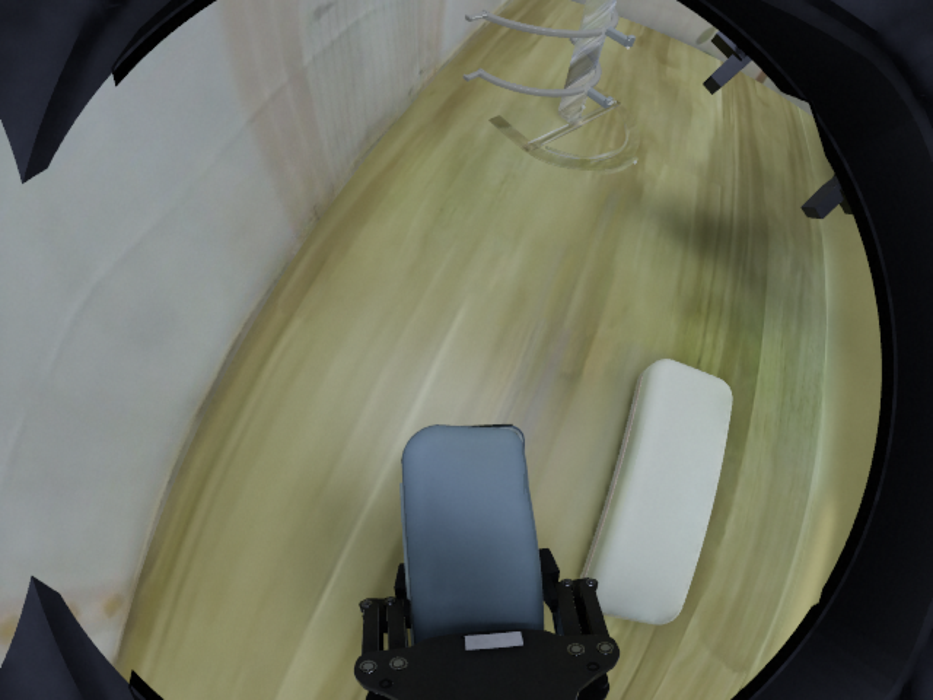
The cream glasses case at pixel column 671, row 473 sits 0.126 meters from the gripper's fingertips.
The camera's distance to the clear display rack at pixel column 588, row 51 comes out to 0.263 meters.
In this image, the clear display rack at pixel column 588, row 51 sits on the gripper's right.
